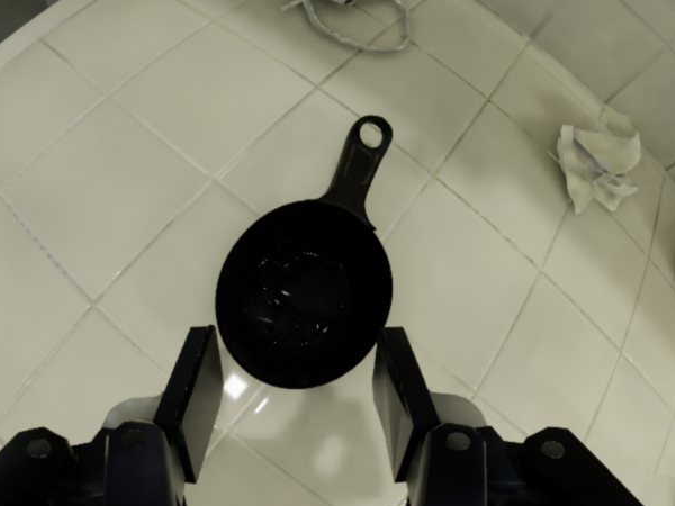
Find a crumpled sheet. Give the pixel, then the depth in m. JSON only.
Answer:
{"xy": [597, 168], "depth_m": 0.348}

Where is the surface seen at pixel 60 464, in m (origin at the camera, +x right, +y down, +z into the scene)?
(-0.048, 0.038, 0.057)

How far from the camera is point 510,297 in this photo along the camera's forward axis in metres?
0.287

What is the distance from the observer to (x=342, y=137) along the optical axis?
0.967 ft

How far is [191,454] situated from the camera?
0.258ft

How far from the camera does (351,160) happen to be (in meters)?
0.242

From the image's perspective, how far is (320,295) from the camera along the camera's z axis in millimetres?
247

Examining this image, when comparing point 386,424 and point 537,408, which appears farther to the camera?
point 537,408

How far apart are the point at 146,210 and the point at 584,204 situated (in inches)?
13.90

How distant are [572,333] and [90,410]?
33.7cm

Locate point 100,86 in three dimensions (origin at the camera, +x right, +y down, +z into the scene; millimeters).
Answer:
(-177, -127, 267)

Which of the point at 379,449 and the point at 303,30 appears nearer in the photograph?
the point at 379,449

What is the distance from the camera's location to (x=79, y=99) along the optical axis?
259 mm

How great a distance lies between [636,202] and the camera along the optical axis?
1.175ft

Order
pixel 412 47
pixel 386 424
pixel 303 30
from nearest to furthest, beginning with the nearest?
1. pixel 386 424
2. pixel 303 30
3. pixel 412 47

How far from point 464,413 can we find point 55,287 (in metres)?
0.241

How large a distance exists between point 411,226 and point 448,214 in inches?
1.28

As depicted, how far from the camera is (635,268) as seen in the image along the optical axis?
1.085ft
